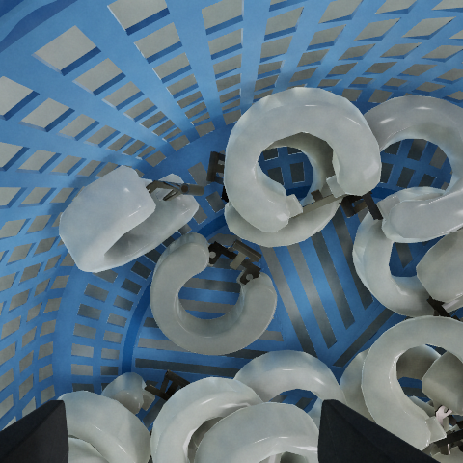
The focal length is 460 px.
The separation between the fingertips and the float near (275, 207) measures sixty-three millimetres.
The fingertips would draw even with the white float near (218, 340) after a forward move of fifty-six millimetres.
Along the gripper's own axes, the spot at (382, 86) is offset from the fingertips by fifty-six millimetres right, sixty-seven millimetres up and sixty-four millimetres forward.
The approach-axis offset between the TCP and the spot at (242, 125) is forty-five millimetres.
The distance from the camera to the spot at (133, 177) is one hundred fifteen millimetres.
To line the gripper up with the spot at (133, 177), it should move fifteen millimetres left and forty-five millimetres up.
Lining my fingers up with the white float near (218, 340) takes a sideways move of nine millimetres right.
